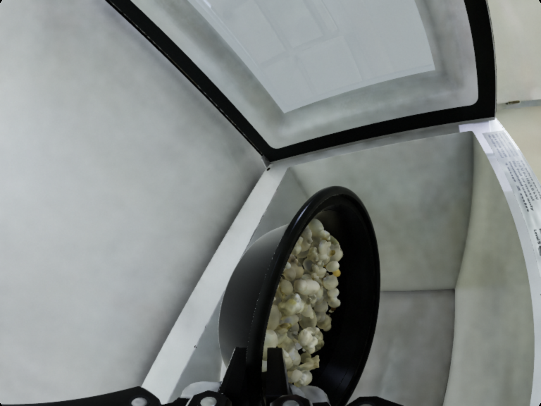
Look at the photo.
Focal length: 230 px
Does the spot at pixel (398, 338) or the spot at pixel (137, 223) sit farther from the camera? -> the spot at pixel (398, 338)
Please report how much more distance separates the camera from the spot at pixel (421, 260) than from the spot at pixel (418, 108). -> ~13.9 centimetres
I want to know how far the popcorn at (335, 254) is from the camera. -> ~16.5 centimetres
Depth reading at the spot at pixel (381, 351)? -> ~33.6 centimetres
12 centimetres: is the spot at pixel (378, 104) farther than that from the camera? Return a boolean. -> true
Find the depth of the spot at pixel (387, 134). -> ~21.5 centimetres
